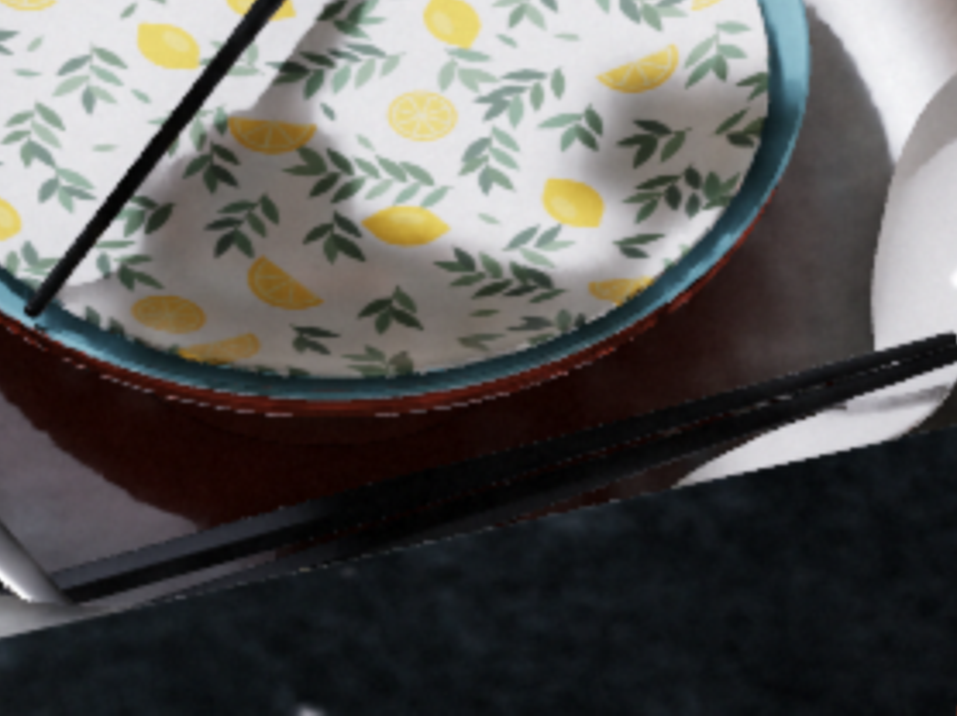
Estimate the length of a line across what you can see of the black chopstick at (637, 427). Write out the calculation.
Physical size ≈ 20.5 cm
Endpoints: (62, 589), (956, 339)
Apparent size = √((956 − 62)² + (589 − 339)²) = 928 px
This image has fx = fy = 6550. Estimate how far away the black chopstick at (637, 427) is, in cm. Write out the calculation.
Distance = focal length × physical size / apparent size = 6550 × 20.5 / 928 = 144.7 cm
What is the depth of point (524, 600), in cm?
111.2
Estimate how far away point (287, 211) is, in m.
1.470
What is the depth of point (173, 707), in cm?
109.2
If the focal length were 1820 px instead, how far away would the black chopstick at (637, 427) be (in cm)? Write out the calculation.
Distance = focal length × physical size / apparent size = 1820 × 20.5 / 928 = 40.2 cm
